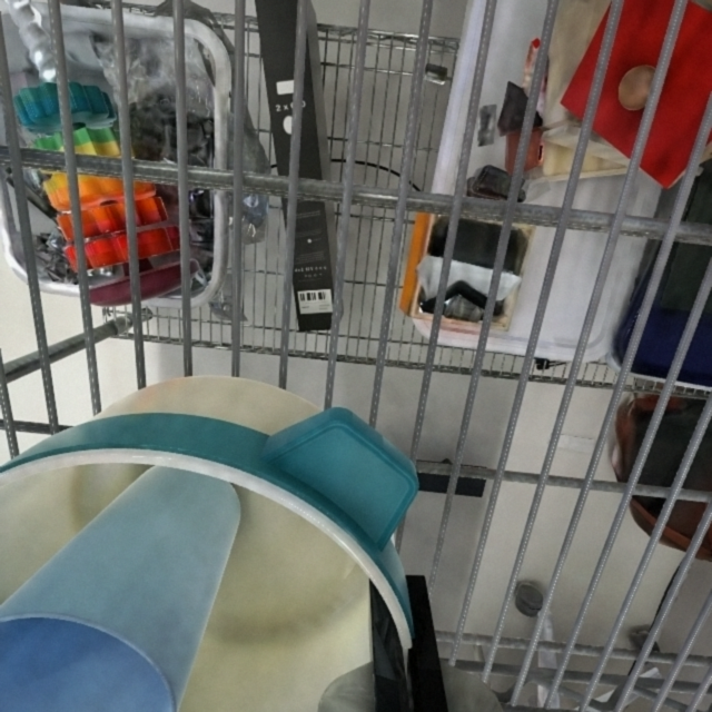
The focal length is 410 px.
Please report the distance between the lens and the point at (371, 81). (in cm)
75.5 centimeters
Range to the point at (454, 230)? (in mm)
151 millimeters
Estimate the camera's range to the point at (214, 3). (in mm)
723 millimeters
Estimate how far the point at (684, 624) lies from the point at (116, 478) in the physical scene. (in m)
1.495 meters
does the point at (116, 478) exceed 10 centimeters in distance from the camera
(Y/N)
Y
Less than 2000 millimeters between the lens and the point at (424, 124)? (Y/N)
Y
